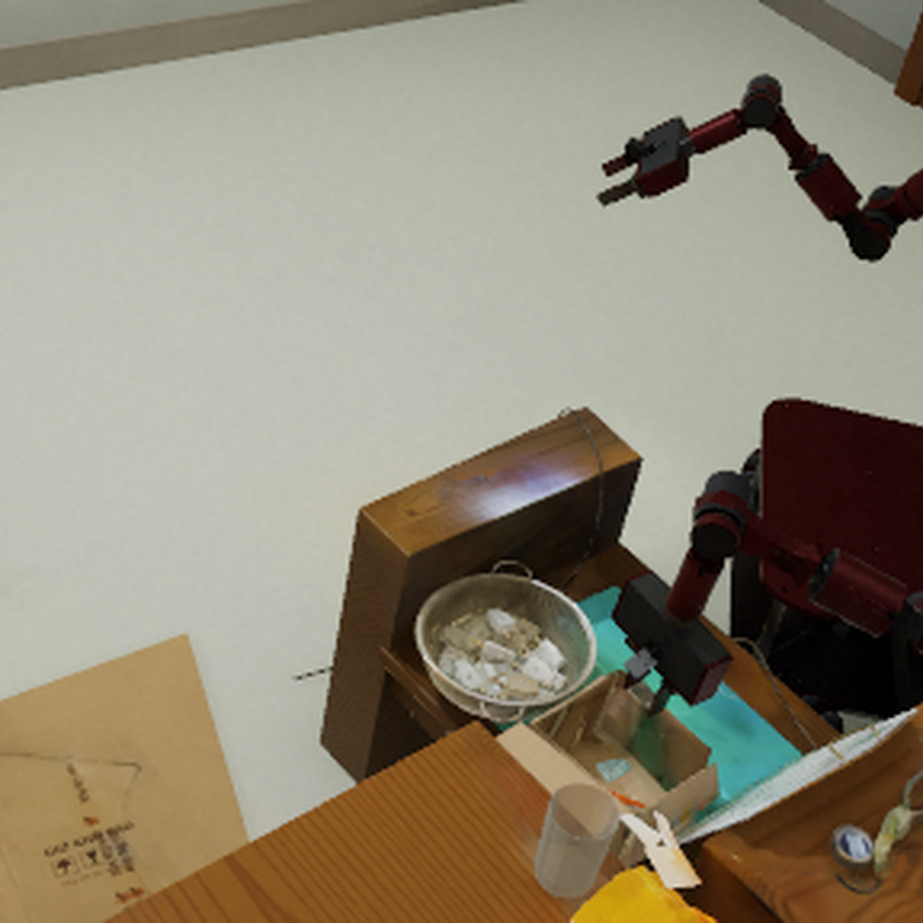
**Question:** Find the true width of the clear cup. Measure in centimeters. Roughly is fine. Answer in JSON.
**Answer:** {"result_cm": 7}

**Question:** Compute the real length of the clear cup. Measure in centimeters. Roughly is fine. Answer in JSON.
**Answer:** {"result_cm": 13}

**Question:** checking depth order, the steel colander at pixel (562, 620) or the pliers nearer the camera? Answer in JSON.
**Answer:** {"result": "pliers"}

